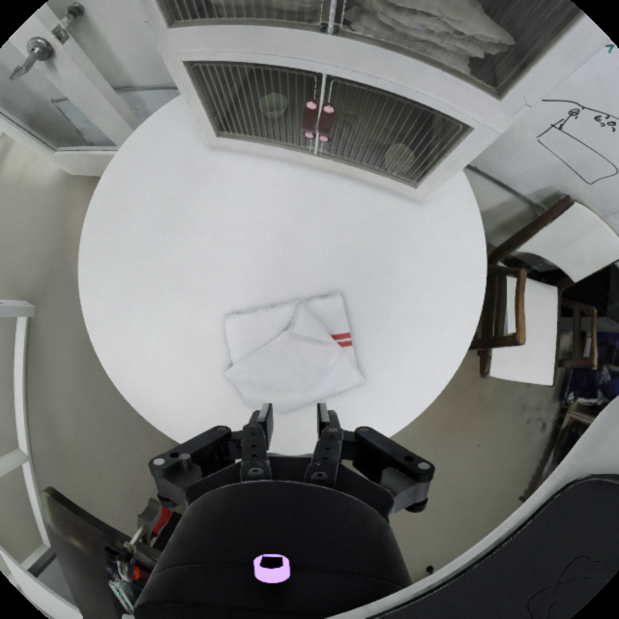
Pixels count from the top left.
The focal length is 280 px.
Input: The white cloth at <280, 342> to the spot at <221, 353>, how far?
[A] 11.4 centimetres [B] 17.6 centimetres [C] 27.2 centimetres
Output: A
Input: Please tell me the depth of the white cloth at <280, 342> as seen from the camera.
[A] 12.1 centimetres [B] 48.6 centimetres [C] 24.3 centimetres [D] 97.1 centimetres
Output: B
Input: For this image, determine the depth of the spot at <230, 177>.
[A] 49.3 centimetres [B] 26.1 centimetres [C] 13.8 centimetres
Output: A
Input: Looking at this photo, what's the depth of the spot at <372, 271>?
[A] 50.3 centimetres [B] 33.0 centimetres
Output: A
Input: Tell me the distance from the viewpoint to the spot at <169, 360>.
[A] 27.6 centimetres [B] 48.9 centimetres
Output: B
Input: From the camera, how far is the spot at <401, 418>?
[A] 50.6 centimetres [B] 26.2 centimetres
Output: A
